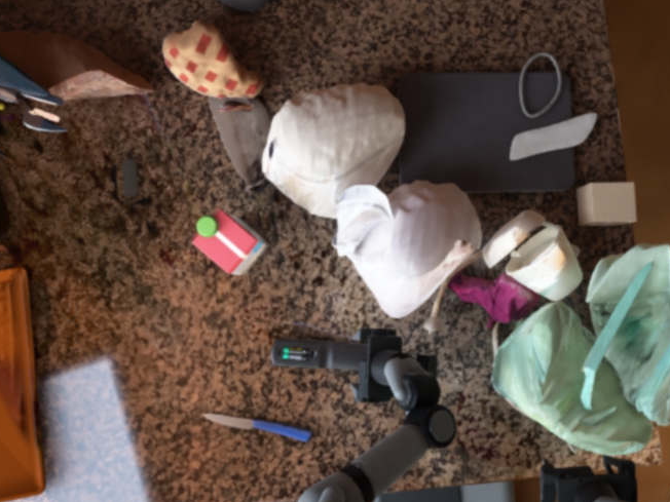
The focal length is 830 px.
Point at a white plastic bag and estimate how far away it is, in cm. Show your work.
Position in the image: (401, 245)
Endpoints: (356, 268), (458, 186)
Apparent size = sqrt((458 - 356)^2 + (268 - 186)^2) = 131 px
Physical size ≈ 23.4 cm
Distance from the camera = focal length * physical size / apparent size = 830 * 23.4 / 131 = 148.3 cm
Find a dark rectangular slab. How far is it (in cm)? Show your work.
Position in the image: (466, 107)
Endpoints: (484, 72), (488, 191)
Apparent size = sqrt((488 - 484)^2 + (191 - 72)^2) = 119 px
Physical size ≈ 23.0 cm
Distance from the camera = focal length * physical size / apparent size = 830 * 23.0 / 119 = 160.4 cm
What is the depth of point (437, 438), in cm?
123.8
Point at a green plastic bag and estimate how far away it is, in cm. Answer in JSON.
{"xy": [590, 375], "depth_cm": 131.8}
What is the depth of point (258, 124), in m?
1.569
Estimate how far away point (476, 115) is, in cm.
156.6
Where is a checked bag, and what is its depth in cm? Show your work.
Position in the image: (194, 60)
Endpoints: (176, 30), (237, 97)
Apparent size = sqrt((237 - 176)^2 + (97 - 30)^2) = 91 px
Physical size ≈ 16.3 cm
Distance from the camera = focal length * physical size / apparent size = 830 * 16.3 / 91 = 148.7 cm
